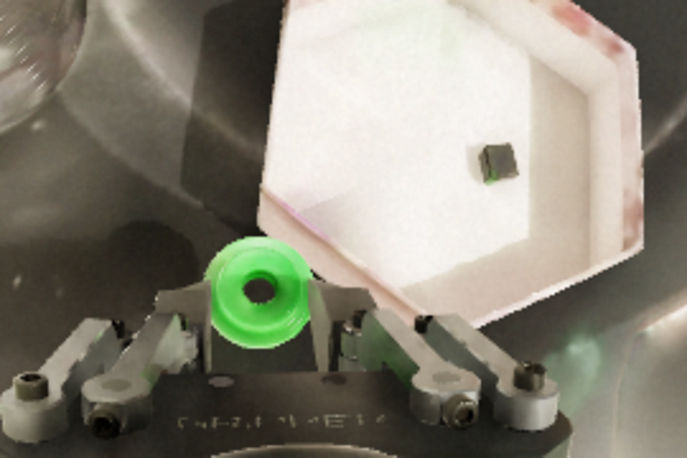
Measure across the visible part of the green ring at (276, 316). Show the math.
Actual span: about 3.3 cm
Opposite edges: (258, 237), (258, 348)
Span in pixels = 348 - 237 = 111 px
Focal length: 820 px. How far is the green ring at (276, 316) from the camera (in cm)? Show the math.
Depth = focal length * actual span / span in pixels = 820 * 3.3 / 111 = 24.4 cm
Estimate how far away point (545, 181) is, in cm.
30.5
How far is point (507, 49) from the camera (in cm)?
32.6
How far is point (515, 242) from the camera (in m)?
0.297
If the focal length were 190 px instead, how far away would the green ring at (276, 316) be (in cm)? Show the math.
Depth = focal length * actual span / span in pixels = 190 * 3.3 / 111 = 5.6 cm
